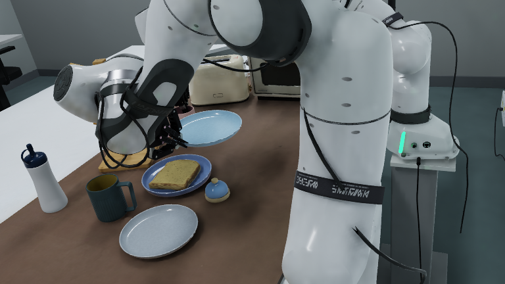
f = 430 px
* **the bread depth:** 120.0 centimetres
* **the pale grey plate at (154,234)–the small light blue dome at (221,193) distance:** 19.4 centimetres
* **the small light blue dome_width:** 6.3 centimetres
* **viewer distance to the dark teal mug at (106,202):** 105.7 centimetres
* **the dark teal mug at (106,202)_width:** 11.0 centimetres
